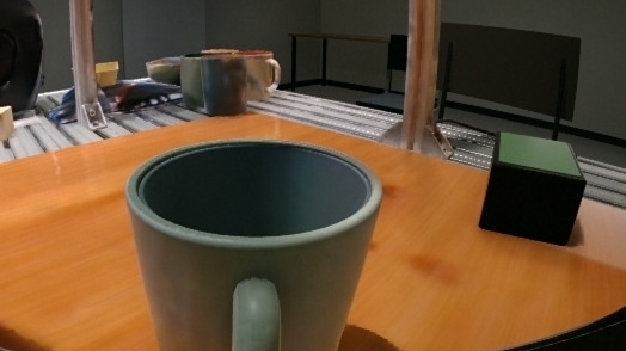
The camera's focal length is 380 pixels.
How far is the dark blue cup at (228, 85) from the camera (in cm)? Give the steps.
Physical size ≈ 7.1 cm
Edge pixels: (202, 85), (247, 85)
Size in pixels = 247 − 202 = 45 px
Depth = focal length × physical size ÷ size in pixels = 380 × 7.1 ÷ 45 = 60.0 cm
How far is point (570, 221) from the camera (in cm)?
21.2
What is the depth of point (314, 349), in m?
0.105
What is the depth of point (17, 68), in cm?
57.0
